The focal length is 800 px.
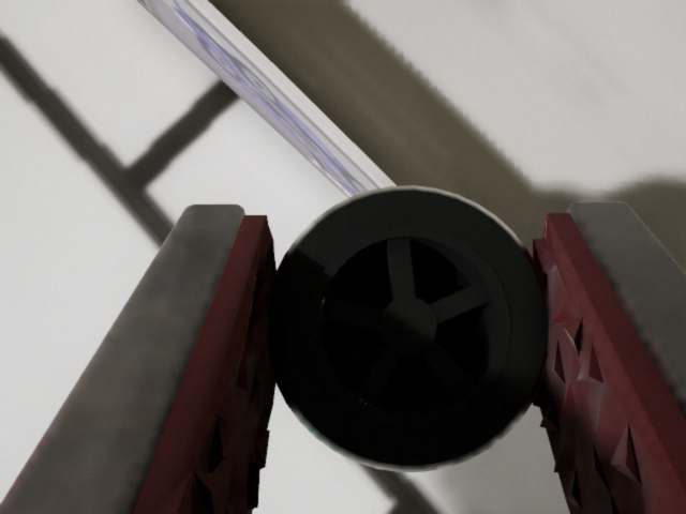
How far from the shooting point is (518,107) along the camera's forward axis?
139 mm

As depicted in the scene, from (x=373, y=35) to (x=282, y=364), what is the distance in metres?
0.089

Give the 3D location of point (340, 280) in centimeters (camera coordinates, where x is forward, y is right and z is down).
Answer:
(7.3, 0.0, 0.2)

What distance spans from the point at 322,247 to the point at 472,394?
0.017m

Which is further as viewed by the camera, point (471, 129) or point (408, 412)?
point (471, 129)

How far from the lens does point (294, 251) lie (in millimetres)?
68

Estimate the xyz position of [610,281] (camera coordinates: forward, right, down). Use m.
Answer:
(0.057, 0.019, 0.002)

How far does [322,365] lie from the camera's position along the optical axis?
6.6 cm

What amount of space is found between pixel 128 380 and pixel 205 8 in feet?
0.228

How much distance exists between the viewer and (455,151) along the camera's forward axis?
14.0 centimetres

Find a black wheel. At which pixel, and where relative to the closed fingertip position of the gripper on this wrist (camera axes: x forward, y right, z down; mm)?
(432, 341), offset (-7, 2, 4)

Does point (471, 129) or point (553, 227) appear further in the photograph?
point (471, 129)

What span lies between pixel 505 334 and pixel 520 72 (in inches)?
3.36

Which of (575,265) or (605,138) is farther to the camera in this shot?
(605,138)

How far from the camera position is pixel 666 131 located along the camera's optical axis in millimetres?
138

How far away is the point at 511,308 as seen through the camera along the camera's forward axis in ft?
0.218

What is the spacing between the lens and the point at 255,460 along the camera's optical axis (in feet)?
0.203

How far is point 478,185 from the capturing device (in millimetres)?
139
